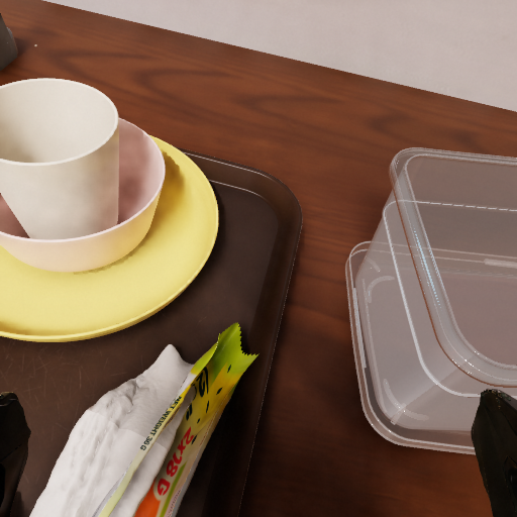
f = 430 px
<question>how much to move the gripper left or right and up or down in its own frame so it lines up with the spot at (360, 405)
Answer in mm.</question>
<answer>63 millimetres right; 120 millimetres down</answer>
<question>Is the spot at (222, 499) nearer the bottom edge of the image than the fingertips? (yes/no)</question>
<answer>Yes</answer>
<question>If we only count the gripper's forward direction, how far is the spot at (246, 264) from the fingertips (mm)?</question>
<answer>201 millimetres</answer>
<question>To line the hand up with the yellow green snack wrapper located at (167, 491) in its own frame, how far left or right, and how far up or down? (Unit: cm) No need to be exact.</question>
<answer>4 centimetres left; 12 centimetres down</answer>
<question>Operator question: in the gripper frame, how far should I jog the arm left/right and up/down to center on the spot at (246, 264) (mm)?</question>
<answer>6 millimetres left; 68 millimetres down</answer>
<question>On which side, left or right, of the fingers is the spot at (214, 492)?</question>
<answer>Left</answer>
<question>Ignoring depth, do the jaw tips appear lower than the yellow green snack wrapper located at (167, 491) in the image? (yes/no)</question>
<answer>No</answer>
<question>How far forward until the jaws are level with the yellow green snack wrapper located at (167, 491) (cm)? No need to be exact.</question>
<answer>6 centimetres</answer>
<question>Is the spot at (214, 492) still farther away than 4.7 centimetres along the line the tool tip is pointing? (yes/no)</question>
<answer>Yes</answer>
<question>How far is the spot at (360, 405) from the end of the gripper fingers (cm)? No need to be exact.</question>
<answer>18 centimetres</answer>
